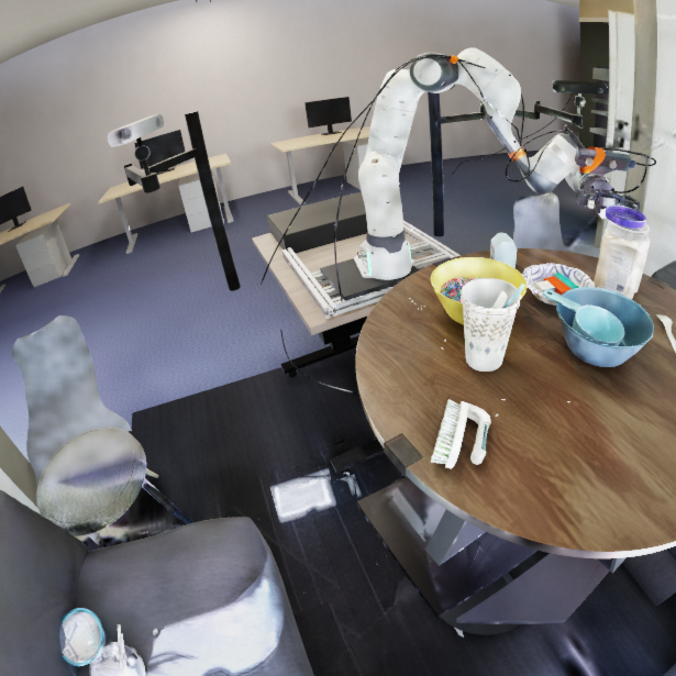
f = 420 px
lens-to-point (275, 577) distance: 110.3 cm.
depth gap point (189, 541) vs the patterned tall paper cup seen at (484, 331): 58.4 cm.
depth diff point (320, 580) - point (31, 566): 49.4 cm.
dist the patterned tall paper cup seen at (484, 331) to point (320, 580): 123.7 cm.
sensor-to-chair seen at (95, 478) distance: 128.9 cm.
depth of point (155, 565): 107.7 cm.
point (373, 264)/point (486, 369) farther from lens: Point (373, 264).
